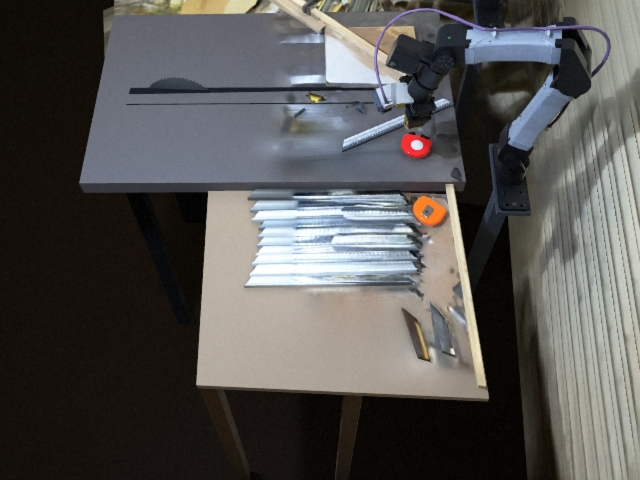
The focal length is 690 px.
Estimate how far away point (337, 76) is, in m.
1.870
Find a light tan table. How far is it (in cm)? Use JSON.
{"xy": [301, 323], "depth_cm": 154.2}
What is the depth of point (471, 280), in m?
2.102
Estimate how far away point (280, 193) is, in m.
1.713
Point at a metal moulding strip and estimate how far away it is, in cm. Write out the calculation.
Position in the image: (365, 211)
Endpoints: (254, 217), (408, 210)
Size in the image = sqrt((408 - 254)^2 + (217 - 210)^2) = 154 px
Real size ≈ 37.8 cm
Distance = focal length * real size / size in the image = 690 * 37.8 / 154 = 169.4 cm
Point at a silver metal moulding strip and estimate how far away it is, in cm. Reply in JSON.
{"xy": [363, 139], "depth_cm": 175.9}
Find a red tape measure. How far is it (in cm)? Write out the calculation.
Position in the image: (408, 144)
Endpoints: (402, 140), (428, 150)
Size in the image = sqrt((428 - 402)^2 + (150 - 140)^2) = 28 px
Real size ≈ 7.3 cm
Distance = focal length * real size / size in the image = 690 * 7.3 / 28 = 179.9 cm
